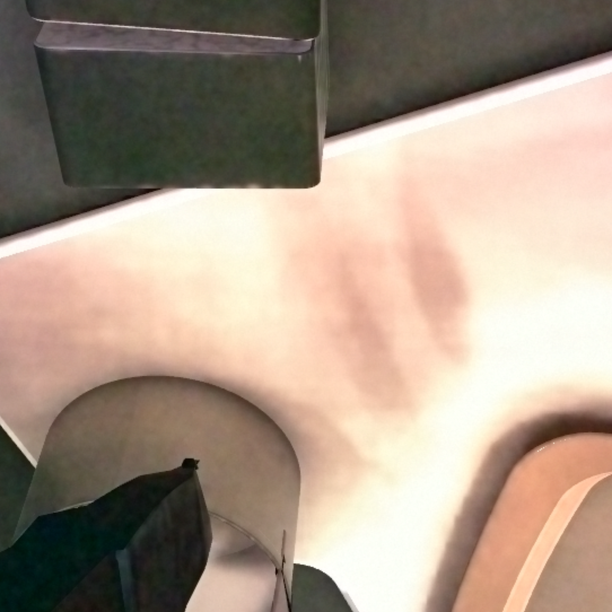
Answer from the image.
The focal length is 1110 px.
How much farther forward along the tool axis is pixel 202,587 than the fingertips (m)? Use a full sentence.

The fingertips would draw level with pixel 202,587 after a forward move of 0.064 m.

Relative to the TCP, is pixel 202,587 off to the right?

Nope.

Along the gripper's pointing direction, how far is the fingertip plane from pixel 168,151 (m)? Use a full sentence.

Only counting the approach direction, pixel 168,151 is forward of the fingertip plane by 0.031 m.

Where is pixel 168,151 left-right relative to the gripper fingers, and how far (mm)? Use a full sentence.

The side offset from the fingertips to pixel 168,151 works out to 39 mm left.

